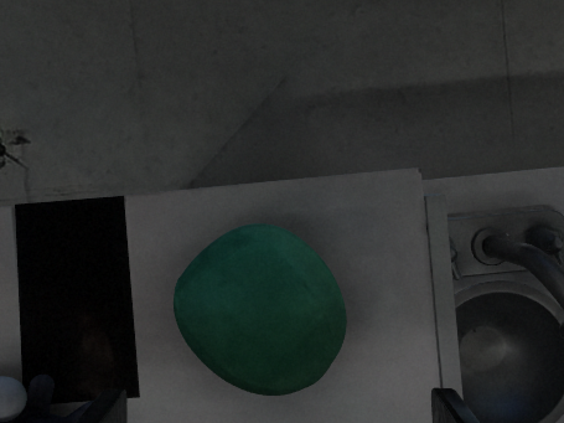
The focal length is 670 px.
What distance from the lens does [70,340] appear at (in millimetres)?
294

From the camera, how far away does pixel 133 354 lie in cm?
29.4

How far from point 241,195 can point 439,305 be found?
98 mm

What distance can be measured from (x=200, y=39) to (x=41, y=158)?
0.327 m

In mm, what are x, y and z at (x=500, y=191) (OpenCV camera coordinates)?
(216, -20, 664)

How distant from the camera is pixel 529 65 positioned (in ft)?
3.600

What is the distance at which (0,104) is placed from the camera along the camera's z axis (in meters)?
1.109

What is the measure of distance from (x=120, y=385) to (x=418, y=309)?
0.441ft

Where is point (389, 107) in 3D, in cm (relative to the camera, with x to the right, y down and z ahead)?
(17.7, -17.1, 110.3)

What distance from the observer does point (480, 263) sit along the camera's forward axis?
2.142 ft

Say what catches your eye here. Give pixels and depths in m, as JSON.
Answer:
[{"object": "green rounded toy", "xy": [252, 273], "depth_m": 0.238}]

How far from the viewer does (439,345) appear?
0.953 ft

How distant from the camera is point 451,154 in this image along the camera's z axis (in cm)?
110.5

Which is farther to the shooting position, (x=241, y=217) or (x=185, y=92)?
(x=185, y=92)

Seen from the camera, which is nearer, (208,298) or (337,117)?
(208,298)

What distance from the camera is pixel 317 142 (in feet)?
3.629

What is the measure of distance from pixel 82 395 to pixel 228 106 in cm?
84.9

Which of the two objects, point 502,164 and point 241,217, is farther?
point 502,164
